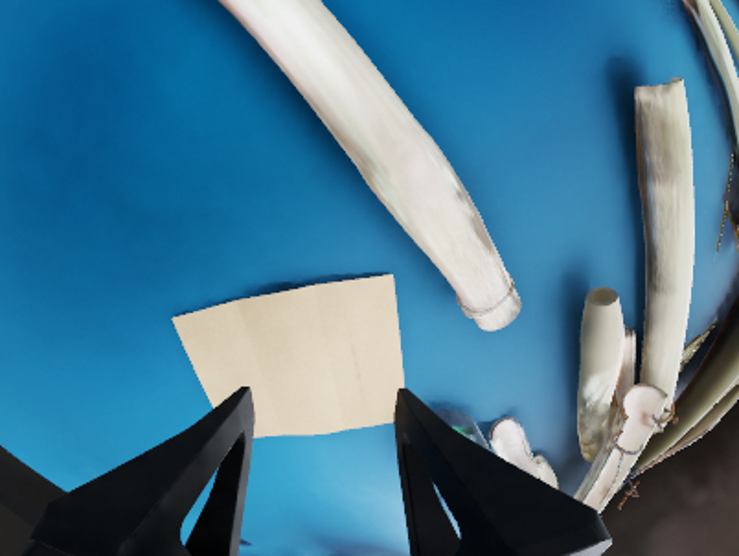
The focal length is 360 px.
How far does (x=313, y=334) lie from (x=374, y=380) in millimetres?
39

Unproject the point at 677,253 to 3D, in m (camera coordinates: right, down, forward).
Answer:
(0.144, -0.013, 0.125)

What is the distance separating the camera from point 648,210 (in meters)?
0.130

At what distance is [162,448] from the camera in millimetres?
60

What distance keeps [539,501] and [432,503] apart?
4.8 cm

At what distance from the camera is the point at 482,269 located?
0.396 ft

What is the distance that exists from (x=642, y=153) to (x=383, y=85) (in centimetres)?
11.5

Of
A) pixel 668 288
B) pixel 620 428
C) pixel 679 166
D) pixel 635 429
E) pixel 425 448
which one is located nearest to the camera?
pixel 425 448

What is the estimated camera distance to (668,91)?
9.3cm

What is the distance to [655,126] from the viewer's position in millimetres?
104

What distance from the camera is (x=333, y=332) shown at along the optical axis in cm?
15.1

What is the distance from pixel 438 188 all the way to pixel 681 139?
11.1cm

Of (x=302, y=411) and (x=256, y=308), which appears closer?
(x=256, y=308)

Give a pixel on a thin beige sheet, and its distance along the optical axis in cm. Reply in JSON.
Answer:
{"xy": [353, 335], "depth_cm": 15.3}

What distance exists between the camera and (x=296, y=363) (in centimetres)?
15.5

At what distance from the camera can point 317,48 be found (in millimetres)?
87

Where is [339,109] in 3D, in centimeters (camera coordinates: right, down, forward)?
(-0.8, -4.9, 9.6)

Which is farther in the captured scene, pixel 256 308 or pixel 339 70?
pixel 256 308

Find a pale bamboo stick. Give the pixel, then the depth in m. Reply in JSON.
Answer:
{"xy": [675, 170], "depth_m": 0.108}
